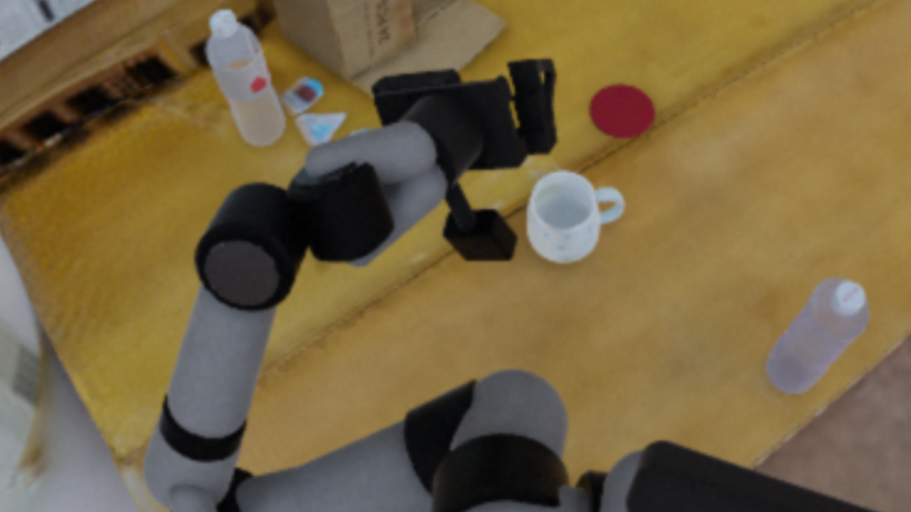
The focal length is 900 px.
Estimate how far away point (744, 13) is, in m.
1.308
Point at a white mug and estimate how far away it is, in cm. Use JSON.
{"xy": [572, 217], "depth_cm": 118.6}
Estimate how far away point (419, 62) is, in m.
1.215
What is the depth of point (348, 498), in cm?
65.6
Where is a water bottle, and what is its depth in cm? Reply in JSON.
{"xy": [244, 77], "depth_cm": 101.5}
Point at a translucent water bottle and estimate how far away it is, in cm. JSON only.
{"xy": [791, 375], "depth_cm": 106.1}
